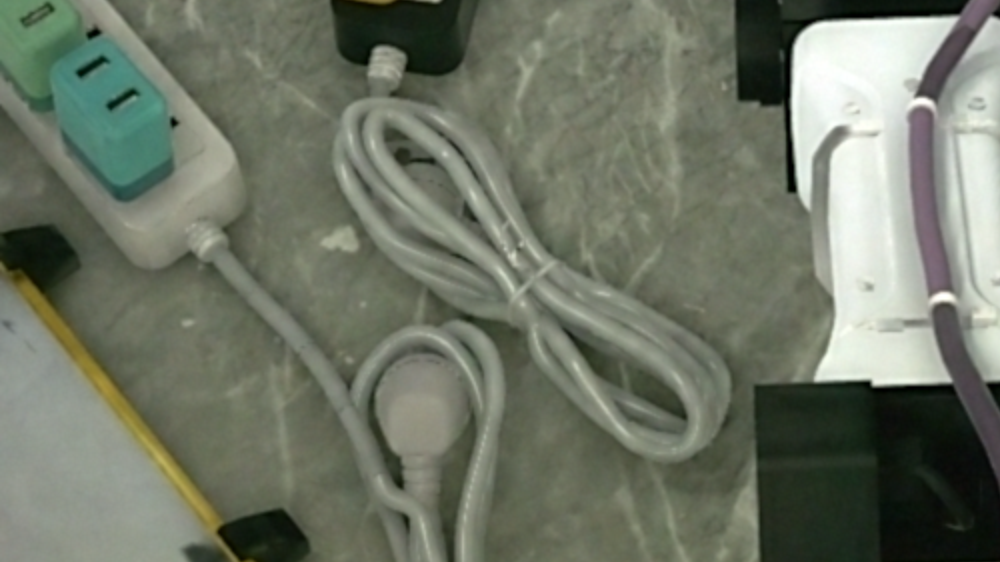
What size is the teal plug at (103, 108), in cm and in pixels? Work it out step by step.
True size ≈ 5.9 cm
Edge pixels: (60, 60), (167, 179)
Size in the image = √((167 − 60)² + (179 − 60)²) = 160 px
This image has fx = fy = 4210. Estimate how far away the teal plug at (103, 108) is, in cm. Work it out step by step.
Depth = focal length × true size / size in the image = 4210 × 5.9 / 160 = 155.2 cm
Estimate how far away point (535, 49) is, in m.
1.580
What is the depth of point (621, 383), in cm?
150.5
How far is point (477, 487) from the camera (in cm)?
144.6
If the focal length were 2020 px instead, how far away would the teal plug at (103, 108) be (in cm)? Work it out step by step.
Depth = focal length × true size / size in the image = 2020 × 5.9 / 160 = 74.5 cm
